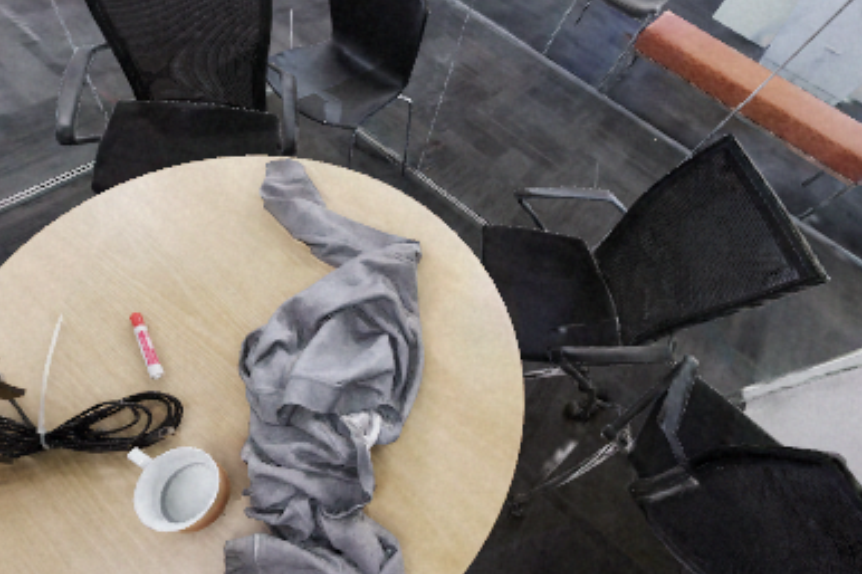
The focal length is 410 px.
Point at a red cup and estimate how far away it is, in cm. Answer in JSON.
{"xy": [164, 492], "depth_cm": 55.5}
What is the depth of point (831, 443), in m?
1.255
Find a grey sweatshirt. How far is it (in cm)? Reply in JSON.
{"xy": [333, 342], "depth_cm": 66.6}
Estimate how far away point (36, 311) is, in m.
0.645
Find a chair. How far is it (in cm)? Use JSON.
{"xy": [554, 307], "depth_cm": 121.2}
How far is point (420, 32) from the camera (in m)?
1.409
